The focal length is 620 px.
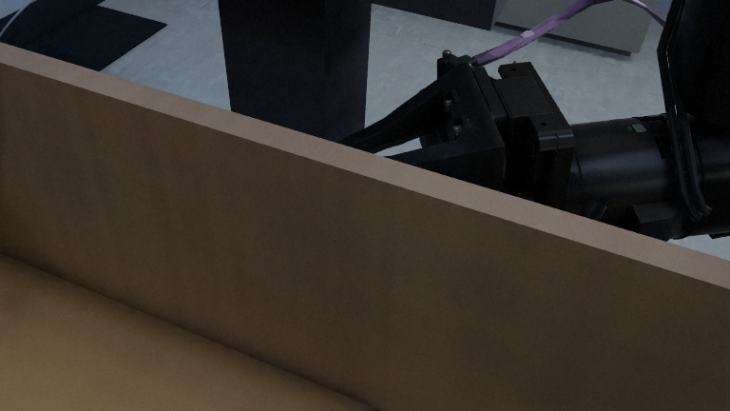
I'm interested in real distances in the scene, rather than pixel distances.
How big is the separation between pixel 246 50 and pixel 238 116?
9.1cm

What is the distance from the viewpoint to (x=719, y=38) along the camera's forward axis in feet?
0.753

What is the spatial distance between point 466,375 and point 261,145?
12.3 centimetres

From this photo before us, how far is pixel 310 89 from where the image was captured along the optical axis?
0.305 m

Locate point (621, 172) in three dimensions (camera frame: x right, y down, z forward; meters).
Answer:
(0.106, -0.014, 0.259)

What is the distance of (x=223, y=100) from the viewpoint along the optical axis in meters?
1.771

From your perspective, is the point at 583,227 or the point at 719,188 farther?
the point at 719,188

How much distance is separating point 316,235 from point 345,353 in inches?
2.76

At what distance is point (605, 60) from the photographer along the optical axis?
204.5cm

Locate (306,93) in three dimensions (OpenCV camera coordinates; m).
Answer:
(-0.029, -0.055, 0.307)

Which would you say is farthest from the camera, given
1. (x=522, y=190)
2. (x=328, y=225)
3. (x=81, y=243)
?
(x=81, y=243)

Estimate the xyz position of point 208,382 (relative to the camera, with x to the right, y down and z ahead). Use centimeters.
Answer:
(-7.6, 8.6, 30.3)

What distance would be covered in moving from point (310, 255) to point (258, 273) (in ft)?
0.112

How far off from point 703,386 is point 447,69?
7.49 inches

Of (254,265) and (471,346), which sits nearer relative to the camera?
(471,346)

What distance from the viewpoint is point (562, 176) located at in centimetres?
24.1

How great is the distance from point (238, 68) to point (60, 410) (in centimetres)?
18.3

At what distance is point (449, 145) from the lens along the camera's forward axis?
242mm

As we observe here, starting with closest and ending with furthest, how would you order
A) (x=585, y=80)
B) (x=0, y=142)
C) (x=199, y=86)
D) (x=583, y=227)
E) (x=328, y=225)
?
(x=583, y=227) < (x=328, y=225) < (x=0, y=142) < (x=199, y=86) < (x=585, y=80)

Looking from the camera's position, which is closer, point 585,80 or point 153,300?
point 153,300

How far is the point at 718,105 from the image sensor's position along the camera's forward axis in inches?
9.51

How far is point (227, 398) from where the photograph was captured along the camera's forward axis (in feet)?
0.976

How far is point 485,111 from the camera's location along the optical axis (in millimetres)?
247
